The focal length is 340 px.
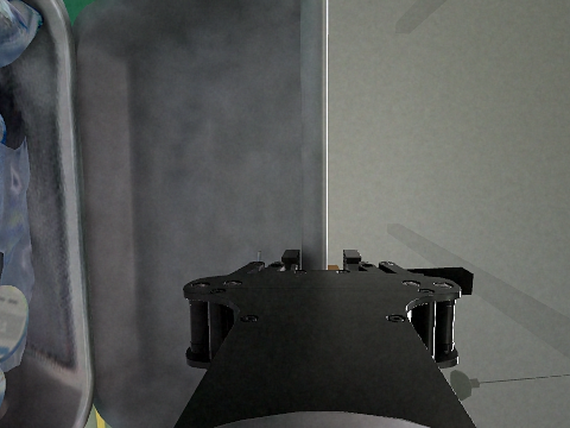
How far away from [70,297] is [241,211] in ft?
0.57

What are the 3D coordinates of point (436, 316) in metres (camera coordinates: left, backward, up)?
(-0.050, -0.105, -0.034)

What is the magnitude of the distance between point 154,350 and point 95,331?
2.20 inches

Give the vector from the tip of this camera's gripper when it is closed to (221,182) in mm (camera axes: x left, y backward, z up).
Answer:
(68, -92, 53)

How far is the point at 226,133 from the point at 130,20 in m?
0.12

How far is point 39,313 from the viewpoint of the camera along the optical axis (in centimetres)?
30.4

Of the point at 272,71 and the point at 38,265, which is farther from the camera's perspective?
the point at 38,265

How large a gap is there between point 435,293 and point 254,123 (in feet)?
0.59

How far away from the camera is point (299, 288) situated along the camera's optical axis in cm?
10.7

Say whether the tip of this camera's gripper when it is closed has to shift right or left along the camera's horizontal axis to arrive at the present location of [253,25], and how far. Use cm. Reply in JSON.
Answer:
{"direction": "left", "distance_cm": 4.1}

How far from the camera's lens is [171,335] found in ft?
1.07

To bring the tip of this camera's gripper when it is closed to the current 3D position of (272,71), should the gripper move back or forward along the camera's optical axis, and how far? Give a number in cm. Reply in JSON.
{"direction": "forward", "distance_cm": 5.1}

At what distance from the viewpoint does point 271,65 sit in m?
0.23

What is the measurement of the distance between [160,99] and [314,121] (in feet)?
0.67

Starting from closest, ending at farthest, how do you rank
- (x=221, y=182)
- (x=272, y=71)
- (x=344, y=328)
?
(x=344, y=328) → (x=272, y=71) → (x=221, y=182)

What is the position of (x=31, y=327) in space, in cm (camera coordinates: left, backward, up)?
(20.9, -30.3, -9.4)

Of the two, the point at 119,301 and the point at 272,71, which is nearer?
the point at 272,71

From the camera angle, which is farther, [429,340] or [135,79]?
[135,79]

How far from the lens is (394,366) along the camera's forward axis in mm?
61

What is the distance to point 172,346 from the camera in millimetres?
328

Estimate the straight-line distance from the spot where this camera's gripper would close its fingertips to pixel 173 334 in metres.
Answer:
0.21

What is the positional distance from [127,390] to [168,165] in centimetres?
21.6

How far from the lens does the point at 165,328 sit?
13.11 inches

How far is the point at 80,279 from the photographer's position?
30.9 cm

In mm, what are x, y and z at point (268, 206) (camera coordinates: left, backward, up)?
(10, -239, 5)

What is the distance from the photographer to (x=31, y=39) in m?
0.28

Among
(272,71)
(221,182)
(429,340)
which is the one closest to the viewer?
(429,340)
